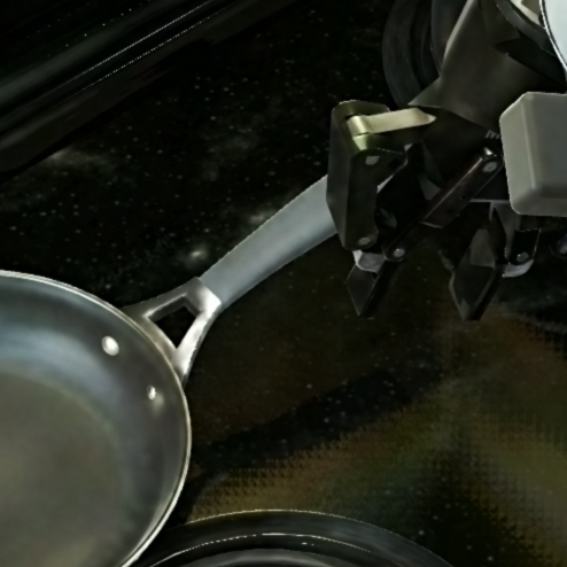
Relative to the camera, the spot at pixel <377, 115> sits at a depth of 92.3 centimetres.
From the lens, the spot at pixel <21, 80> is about 133.7 centimetres away.
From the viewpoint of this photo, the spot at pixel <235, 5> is 139.2 centimetres away.
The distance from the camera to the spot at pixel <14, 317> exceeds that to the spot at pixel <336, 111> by 26.4 centimetres.
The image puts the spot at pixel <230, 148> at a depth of 131.6 centimetres.
